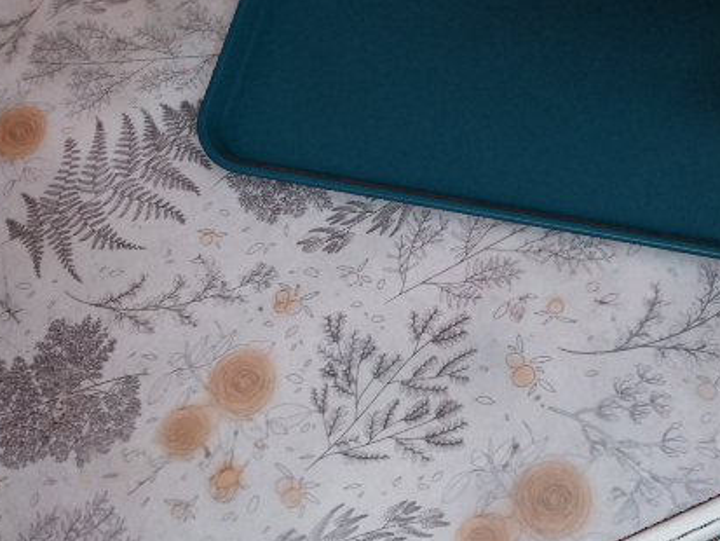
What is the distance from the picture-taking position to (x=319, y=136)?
0.64 metres

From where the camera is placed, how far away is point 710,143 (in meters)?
0.58

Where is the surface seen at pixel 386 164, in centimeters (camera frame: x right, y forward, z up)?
(1.5, 62.2, 6.2)

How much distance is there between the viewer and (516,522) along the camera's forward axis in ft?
1.76

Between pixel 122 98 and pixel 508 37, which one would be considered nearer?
pixel 508 37

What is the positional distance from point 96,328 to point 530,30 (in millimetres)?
315

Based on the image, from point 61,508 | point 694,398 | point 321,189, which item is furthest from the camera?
point 321,189

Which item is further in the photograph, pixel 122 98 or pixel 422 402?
pixel 122 98

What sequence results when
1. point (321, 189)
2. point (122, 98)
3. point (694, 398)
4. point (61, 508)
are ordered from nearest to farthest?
point (694, 398) → point (61, 508) → point (321, 189) → point (122, 98)

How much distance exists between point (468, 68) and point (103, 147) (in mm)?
235

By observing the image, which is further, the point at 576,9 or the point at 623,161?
the point at 576,9

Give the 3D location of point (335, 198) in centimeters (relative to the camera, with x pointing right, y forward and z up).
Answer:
(-1.4, 62.5, 4.3)

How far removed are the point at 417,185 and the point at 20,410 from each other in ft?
0.87

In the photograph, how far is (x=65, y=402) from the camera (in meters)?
0.61

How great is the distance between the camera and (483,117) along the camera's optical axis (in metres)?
0.62

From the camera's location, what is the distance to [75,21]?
715 mm

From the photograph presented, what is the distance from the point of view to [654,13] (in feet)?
2.04

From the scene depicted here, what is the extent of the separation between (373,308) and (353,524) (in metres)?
0.12

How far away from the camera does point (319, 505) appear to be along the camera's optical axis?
0.56 meters

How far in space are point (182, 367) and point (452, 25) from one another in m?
0.26

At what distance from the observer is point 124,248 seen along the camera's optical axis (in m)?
0.64

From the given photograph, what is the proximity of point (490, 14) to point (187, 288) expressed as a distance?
248mm

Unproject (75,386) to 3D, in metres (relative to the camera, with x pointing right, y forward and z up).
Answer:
(-0.165, 0.616, -0.067)
